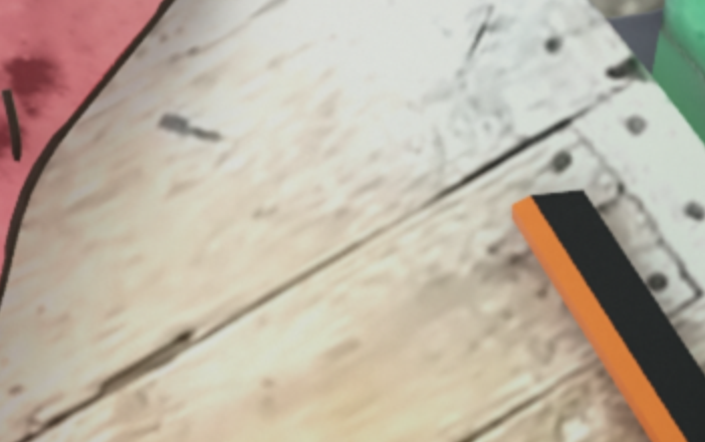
Looking at this photo, what's the depth of the orange black flat bar at x=625, y=318, in meters? Around 0.394 m.
Tell me the distance from the viewpoint to the spot at pixel x=125, y=13. Measure in meters. 0.417 m, roughly.
What's the z-distance of the spot at pixel x=45, y=49 from the camera, in meters? It's 0.400 m away.
Estimate how far from the lens the spot at pixel x=103, y=21 is. Measure in meters. Close to 0.413 m.
Compute the norm of the vector from the orange black flat bar at x=625, y=318 to the spot at pixel x=103, y=21. Measure in meters. Straight line: 0.173 m.
